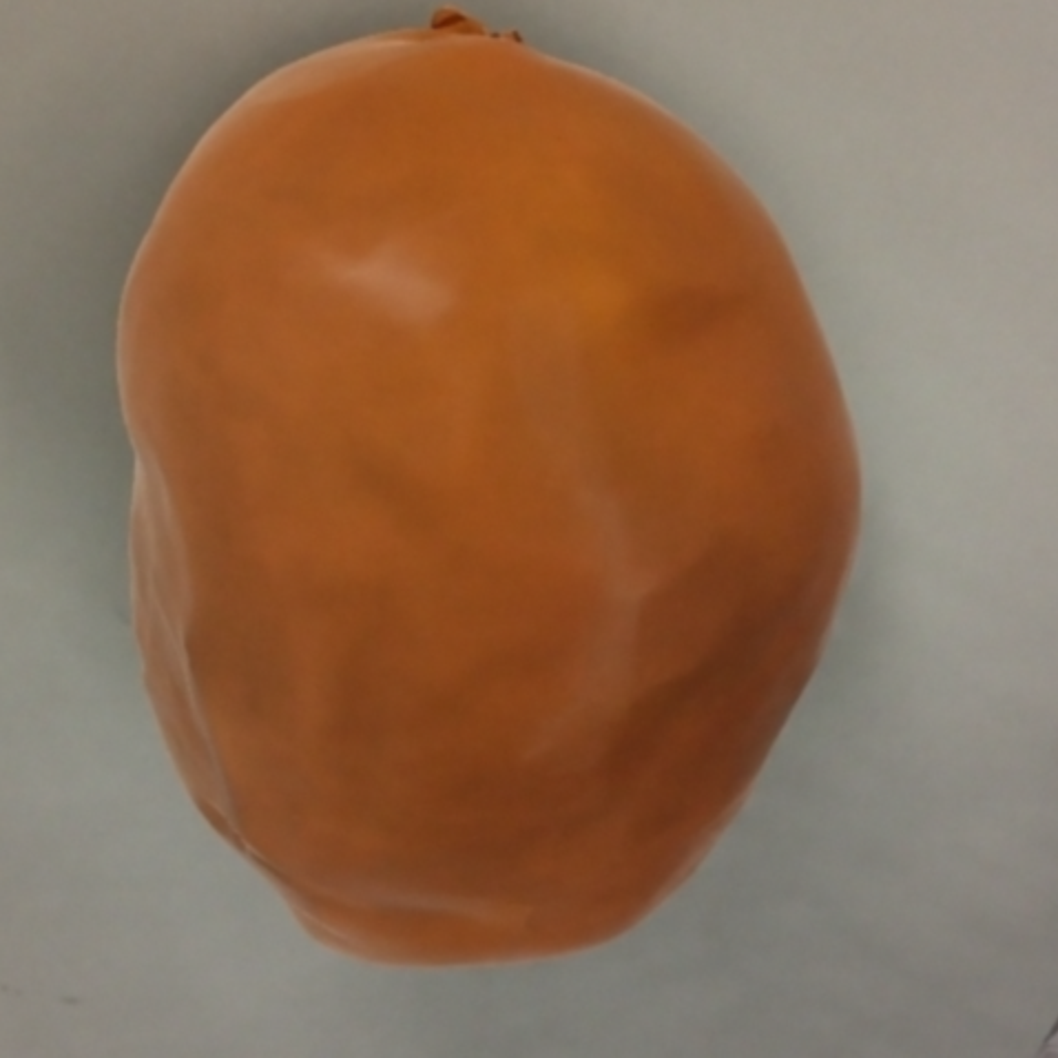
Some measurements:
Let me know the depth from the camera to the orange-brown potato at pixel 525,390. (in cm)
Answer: 10.3cm
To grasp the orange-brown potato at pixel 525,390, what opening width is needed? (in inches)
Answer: 2.3in
